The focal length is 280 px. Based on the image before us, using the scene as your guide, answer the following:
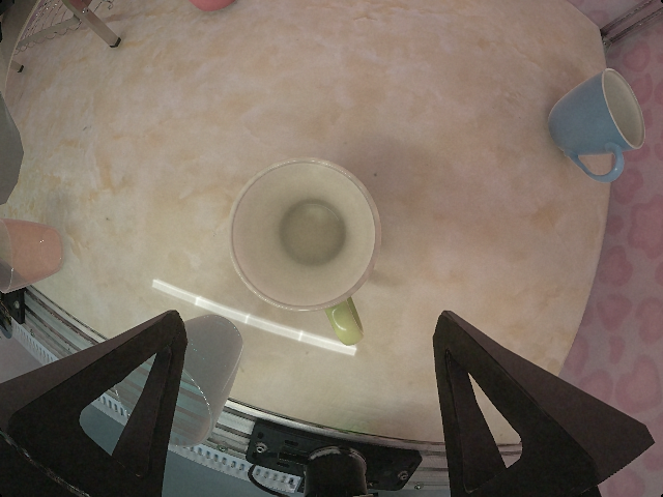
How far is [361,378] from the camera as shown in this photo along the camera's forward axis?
25.9cm

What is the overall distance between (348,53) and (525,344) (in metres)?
0.366

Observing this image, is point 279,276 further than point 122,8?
No

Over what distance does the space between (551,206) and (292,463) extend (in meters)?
0.410

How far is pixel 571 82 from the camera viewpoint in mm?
236

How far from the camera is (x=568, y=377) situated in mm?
292

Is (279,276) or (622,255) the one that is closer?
(279,276)

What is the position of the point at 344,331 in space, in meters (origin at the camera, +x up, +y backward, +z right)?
(-0.048, -0.157, 0.007)

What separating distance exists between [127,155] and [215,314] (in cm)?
19.6

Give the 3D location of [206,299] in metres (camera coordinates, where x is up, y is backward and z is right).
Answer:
(-0.049, -0.252, -0.120)

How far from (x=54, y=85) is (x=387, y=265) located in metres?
0.535

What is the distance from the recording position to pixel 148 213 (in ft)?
0.804

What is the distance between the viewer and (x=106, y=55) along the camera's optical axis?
227mm

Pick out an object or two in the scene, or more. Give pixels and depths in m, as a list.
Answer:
- blue cup [606, 130]: 0.154 m
- silver dish rack [99, 30]: 0.183 m

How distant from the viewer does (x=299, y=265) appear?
9.22 inches

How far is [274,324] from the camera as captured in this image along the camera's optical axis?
254 millimetres

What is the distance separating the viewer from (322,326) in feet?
0.835
